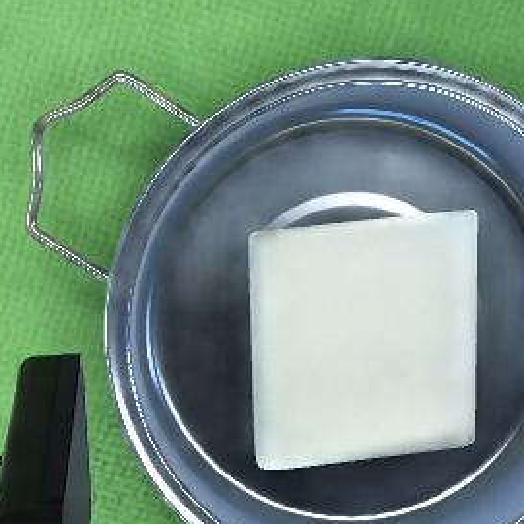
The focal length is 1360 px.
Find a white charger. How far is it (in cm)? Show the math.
Location: (389, 305)
Edges: (362, 221), (369, 457)
Size in the image = sqrt((369 - 362)**2 + (457 - 221)**2) = 236 px
Physical size ~ 4.5 cm
Distance = focal length * physical size / size in the image = 1360 * 4.5 / 236 = 25.9 cm
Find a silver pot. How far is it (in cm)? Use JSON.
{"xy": [472, 497], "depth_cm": 28.2}
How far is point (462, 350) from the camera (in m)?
0.26
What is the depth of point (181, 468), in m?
0.27
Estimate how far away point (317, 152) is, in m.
0.27
